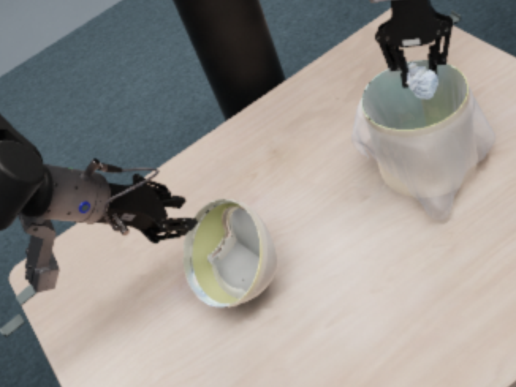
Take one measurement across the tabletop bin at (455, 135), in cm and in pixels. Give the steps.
True size ≈ 17.3 cm
Edge pixels: (367, 86), (476, 166)
Apparent size = √((476 − 367)² + (166 − 86)²) = 135 px
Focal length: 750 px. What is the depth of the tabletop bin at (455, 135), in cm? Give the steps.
Distance = focal length × true size / apparent size = 750 × 17.3 / 135 = 96.1 cm
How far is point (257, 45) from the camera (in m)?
1.216
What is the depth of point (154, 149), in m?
2.138
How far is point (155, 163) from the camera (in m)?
2.096
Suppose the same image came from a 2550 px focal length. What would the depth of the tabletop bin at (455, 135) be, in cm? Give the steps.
Distance = focal length × true size / apparent size = 2550 × 17.3 / 135 = 326.8 cm
